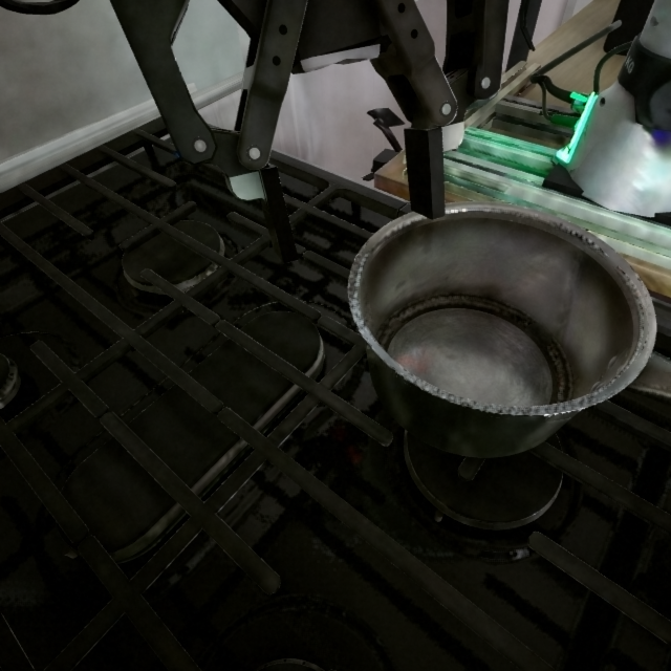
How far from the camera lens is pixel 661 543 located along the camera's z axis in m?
0.256

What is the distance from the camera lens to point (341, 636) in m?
0.248

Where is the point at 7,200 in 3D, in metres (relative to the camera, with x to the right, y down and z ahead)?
(-0.358, -0.147, 0.466)

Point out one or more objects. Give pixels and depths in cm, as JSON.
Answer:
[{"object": "stove grate", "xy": [148, 628], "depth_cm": 20.9}, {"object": "silver pot", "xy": [513, 360], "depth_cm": 29.0}]

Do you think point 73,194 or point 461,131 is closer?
point 461,131

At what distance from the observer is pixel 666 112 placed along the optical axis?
39.9cm

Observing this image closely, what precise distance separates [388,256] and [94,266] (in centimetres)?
36.9

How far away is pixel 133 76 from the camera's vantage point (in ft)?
1.962

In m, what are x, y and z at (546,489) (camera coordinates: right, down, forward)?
(0.135, 0.098, 0.272)

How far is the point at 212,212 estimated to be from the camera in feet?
1.734

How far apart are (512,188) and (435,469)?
0.385m

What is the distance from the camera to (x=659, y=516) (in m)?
0.227

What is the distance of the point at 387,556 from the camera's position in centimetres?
22.3

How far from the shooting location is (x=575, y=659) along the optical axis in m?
0.235

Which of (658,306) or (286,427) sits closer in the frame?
(286,427)

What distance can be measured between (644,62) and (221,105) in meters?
0.596

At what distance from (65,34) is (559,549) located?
2.348 ft

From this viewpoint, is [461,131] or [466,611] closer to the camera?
[461,131]
